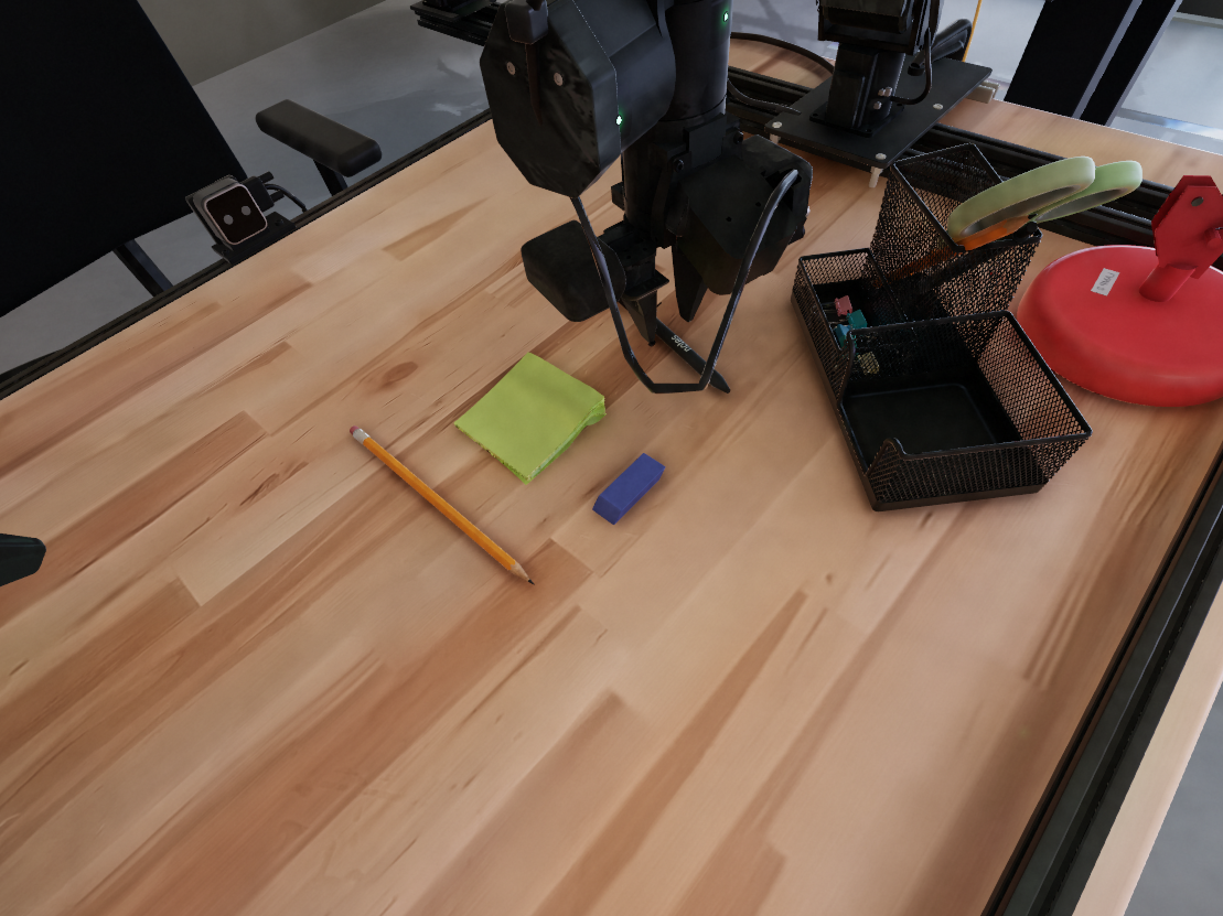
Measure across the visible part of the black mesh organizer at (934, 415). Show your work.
Actual span ~ 22.2 cm
Opposite edges: (890, 166), (976, 500)
Span in pixels = sqrt((976 - 890)**2 + (500 - 166)**2) = 345 px
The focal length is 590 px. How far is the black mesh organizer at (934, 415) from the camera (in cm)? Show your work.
Depth = focal length * actual span / span in pixels = 590 * 22.2 / 345 = 38.0 cm
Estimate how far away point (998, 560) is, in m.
0.337
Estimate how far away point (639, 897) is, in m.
0.266
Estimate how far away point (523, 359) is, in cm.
43.8
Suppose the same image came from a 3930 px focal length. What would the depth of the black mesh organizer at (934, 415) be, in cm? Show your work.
Depth = focal length * actual span / span in pixels = 3930 * 22.2 / 345 = 252.9 cm
